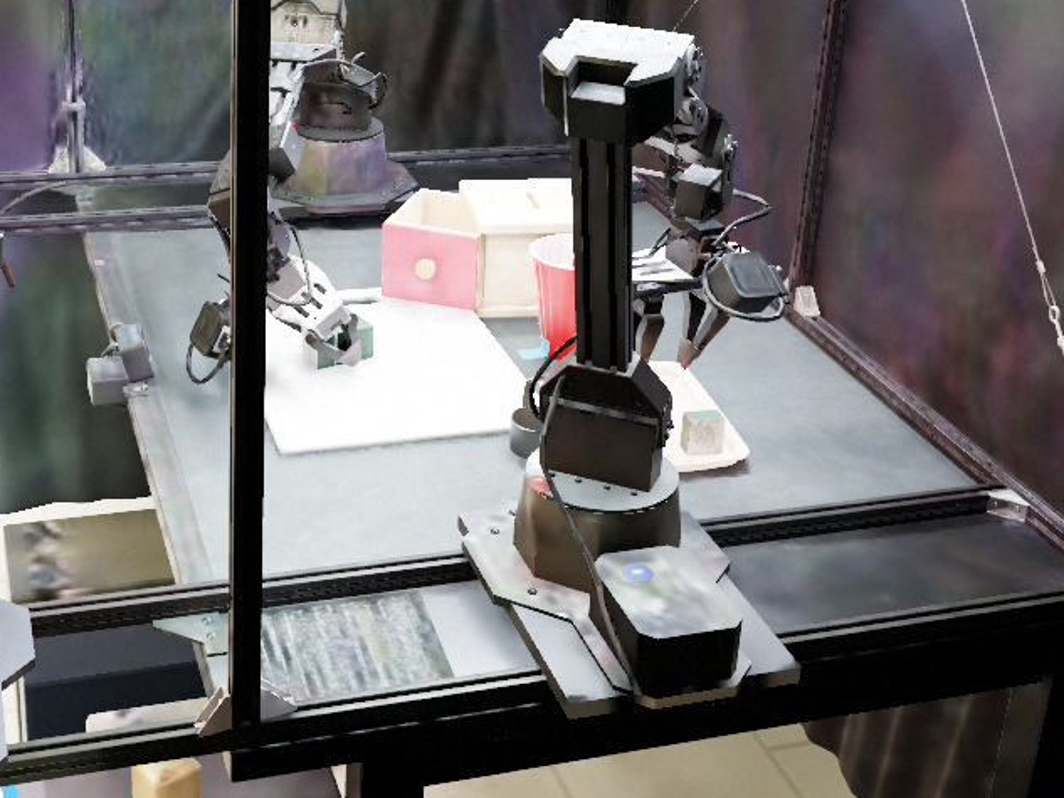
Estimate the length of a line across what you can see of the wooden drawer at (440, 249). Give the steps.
Real span ≈ 11.4 cm
Opposite edges: (383, 245), (483, 252)
Apparent span = √((483 - 383)² + (252 - 245)²) = 100 px
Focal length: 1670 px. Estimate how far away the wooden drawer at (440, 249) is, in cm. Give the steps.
Depth = focal length · real span / apparent span = 1670 · 11.4 / 100 = 190.4 cm
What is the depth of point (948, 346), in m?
1.655
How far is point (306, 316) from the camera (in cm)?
165.9
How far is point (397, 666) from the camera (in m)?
1.265
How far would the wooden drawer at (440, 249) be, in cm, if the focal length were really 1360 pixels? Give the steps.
Depth = focal length · real span / apparent span = 1360 · 11.4 / 100 = 155.0 cm
